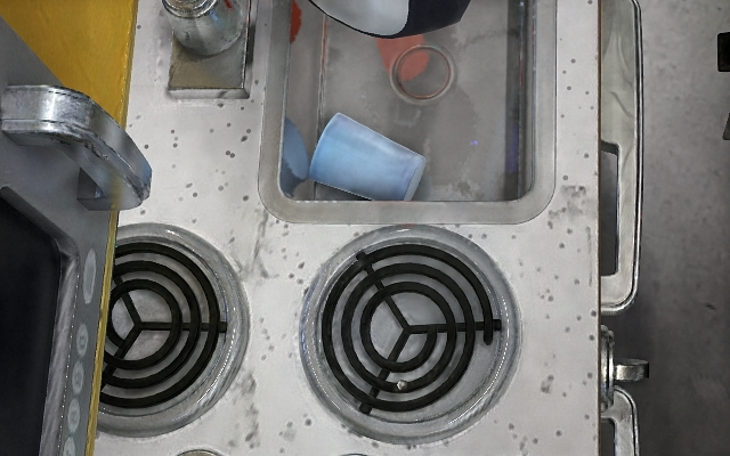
Looking through the camera, the oven knob at (x=626, y=366) is about 0.89 meters away.
The blue cup at (x=399, y=174) lies at roughly 0.94 meters from the camera.
The point at (x=209, y=316) appears at a camera distance of 0.88 meters.
From the lens, the point at (x=202, y=251) is about 0.90 meters away.
